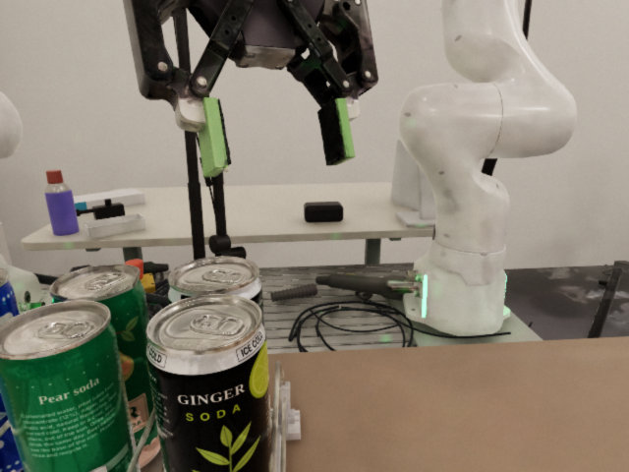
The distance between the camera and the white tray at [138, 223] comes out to 98.0 cm.
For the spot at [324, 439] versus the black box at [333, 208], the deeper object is the black box at [333, 208].
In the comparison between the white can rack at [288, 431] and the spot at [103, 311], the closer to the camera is the spot at [103, 311].
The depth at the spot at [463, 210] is 61.7 cm.
